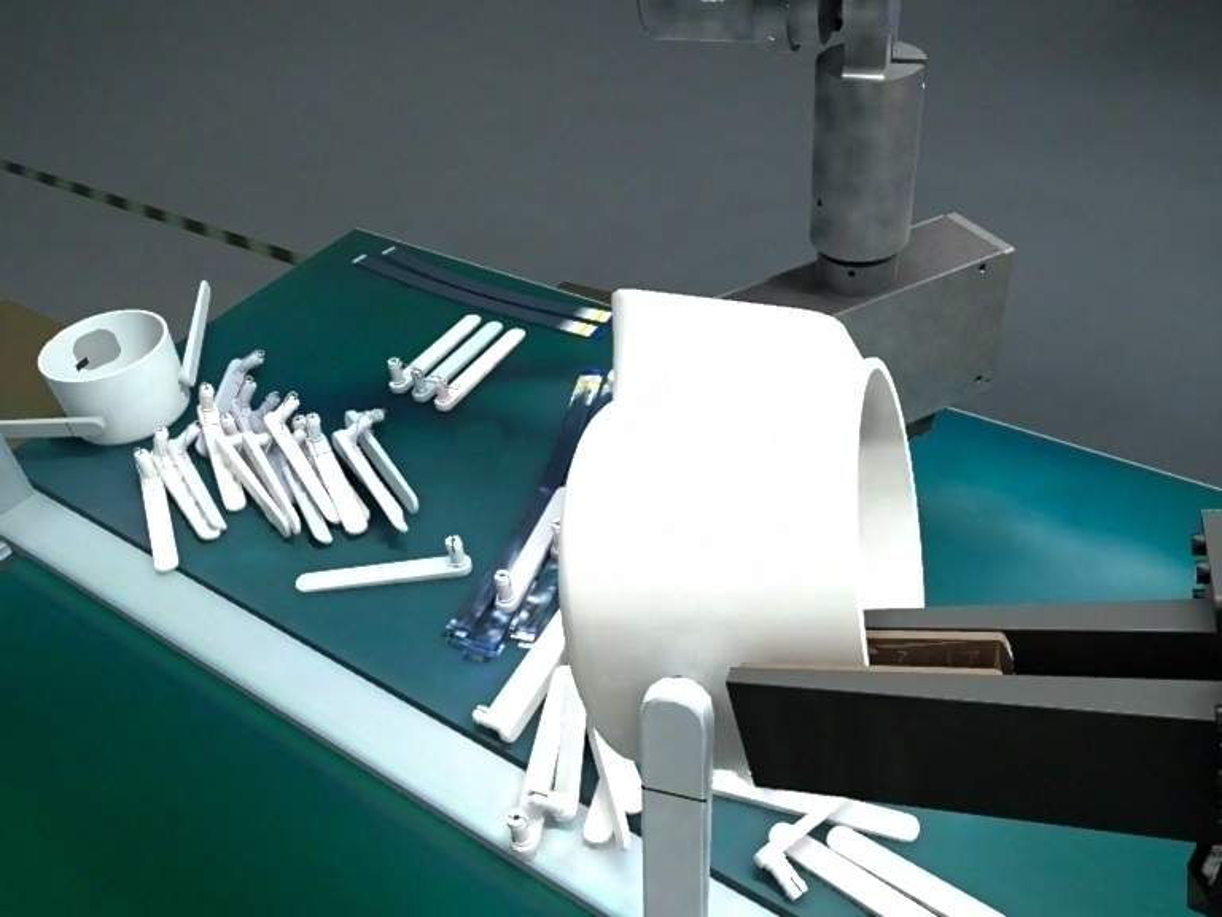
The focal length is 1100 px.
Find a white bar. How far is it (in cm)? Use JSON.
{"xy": [684, 777], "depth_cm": 20.6}
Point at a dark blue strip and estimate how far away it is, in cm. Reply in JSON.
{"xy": [513, 546], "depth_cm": 65.8}
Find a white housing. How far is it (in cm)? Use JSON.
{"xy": [120, 352], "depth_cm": 81.8}
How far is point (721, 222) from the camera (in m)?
2.401
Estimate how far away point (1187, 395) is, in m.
1.816
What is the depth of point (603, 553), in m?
0.211
